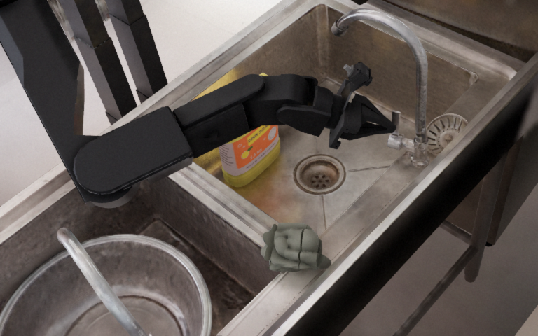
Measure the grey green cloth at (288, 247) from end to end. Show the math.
True size ≈ 9.2 cm
Opposite edges: (262, 247), (322, 247)
Size in pixels = 322 − 262 = 60 px
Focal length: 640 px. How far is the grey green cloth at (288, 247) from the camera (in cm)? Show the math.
Depth = focal length × true size / size in pixels = 640 × 9.2 / 60 = 98.1 cm
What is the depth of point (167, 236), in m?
1.332
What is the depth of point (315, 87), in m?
1.011
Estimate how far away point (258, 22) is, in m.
1.398
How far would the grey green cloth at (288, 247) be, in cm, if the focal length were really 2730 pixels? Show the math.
Depth = focal length × true size / size in pixels = 2730 × 9.2 / 60 = 418.6 cm
